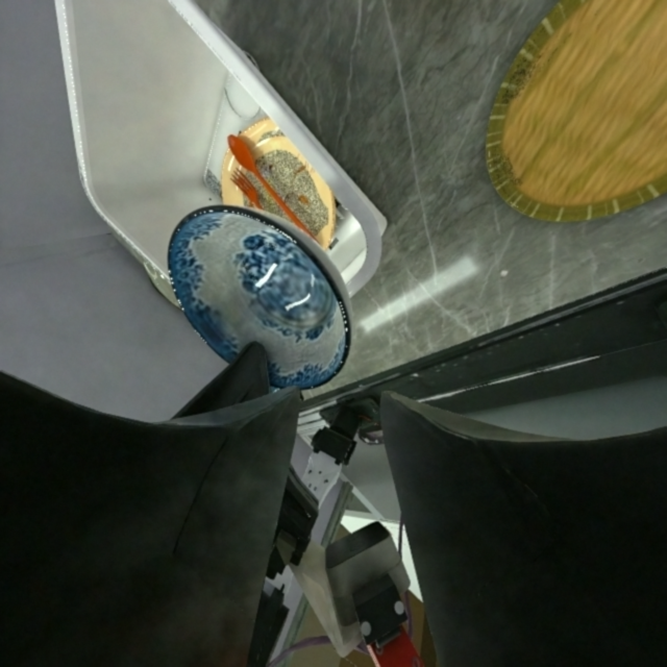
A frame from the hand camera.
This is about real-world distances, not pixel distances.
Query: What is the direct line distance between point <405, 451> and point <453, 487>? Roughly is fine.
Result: 3 cm
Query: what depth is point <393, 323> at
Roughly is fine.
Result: 42 cm
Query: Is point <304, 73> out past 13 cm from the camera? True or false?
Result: True
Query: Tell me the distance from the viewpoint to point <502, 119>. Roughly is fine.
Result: 23 cm
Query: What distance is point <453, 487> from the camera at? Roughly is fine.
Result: 5 cm
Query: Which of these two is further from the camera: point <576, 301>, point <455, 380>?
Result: Point <455, 380>
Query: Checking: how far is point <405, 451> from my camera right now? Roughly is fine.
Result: 8 cm
